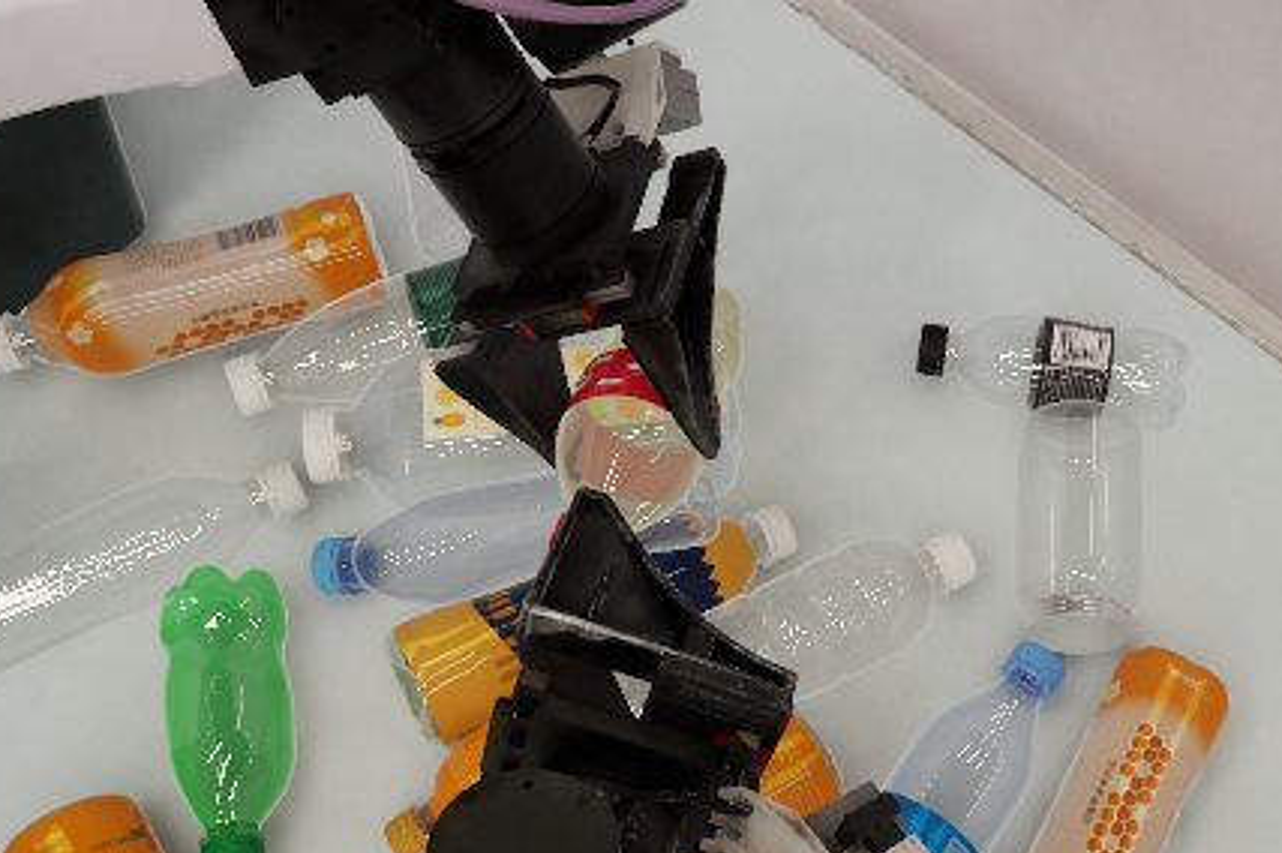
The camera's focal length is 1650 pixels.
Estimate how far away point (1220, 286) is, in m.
1.07
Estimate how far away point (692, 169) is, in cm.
68.0
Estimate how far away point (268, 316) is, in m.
0.93
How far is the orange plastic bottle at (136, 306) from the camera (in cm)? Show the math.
True size ≈ 20.6 cm
Opposite edges: (3, 347), (374, 236)
Apparent size = √((374 − 3)² + (347 − 236)²) = 387 px
Distance from the camera = focal length × true size ÷ apparent size = 1650 × 20.6 ÷ 387 = 87.8 cm
